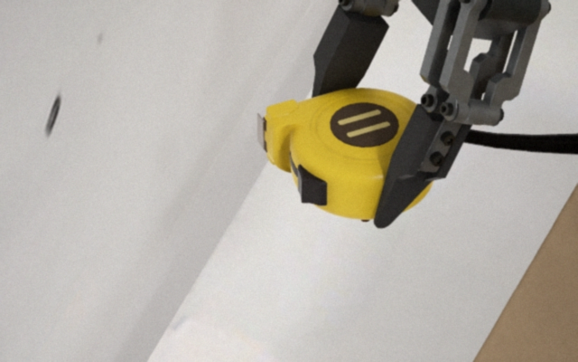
The estimated depth of the yellow tape measure @ (339, 127) from the camera is 85.5 centimeters.
From the viewpoint of this photo, the surface at (541, 330) is 81.5 centimeters away.
Relative to the camera, the surface at (362, 53) sits at a depth of 87.5 centimeters.
